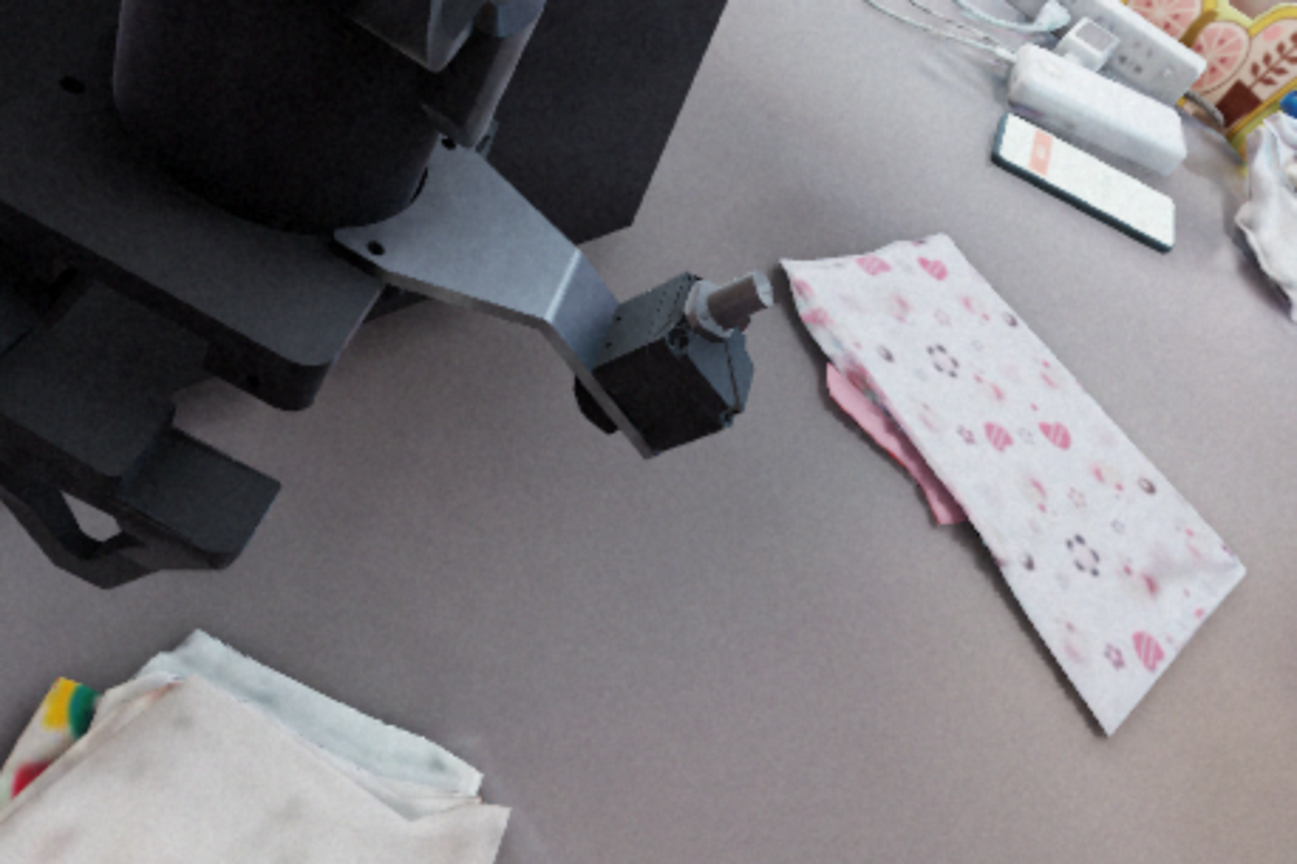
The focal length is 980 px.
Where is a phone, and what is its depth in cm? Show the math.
Pixel: (1029, 160)
Endpoints: (994, 134), (1174, 231)
Apparent span = sqrt((1174 - 994)**2 + (231 - 134)**2) = 204 px
Actual span ~ 15.8 cm
Distance = focal length * actual span / apparent span = 980 * 15.8 / 204 = 75.9 cm
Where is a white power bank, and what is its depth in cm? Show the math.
Pixel: (1040, 100)
Endpoints: (1005, 69), (1186, 153)
Apparent span = sqrt((1186 - 1005)**2 + (153 - 69)**2) = 200 px
Actual span ~ 15.9 cm
Distance = focal length * actual span / apparent span = 980 * 15.9 / 200 = 77.9 cm
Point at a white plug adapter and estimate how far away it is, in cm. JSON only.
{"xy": [1086, 32], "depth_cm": 86.2}
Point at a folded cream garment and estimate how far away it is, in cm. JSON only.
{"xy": [109, 732], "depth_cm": 33.4}
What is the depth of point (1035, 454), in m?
0.590
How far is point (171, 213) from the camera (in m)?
0.165
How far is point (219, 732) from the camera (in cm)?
33.8
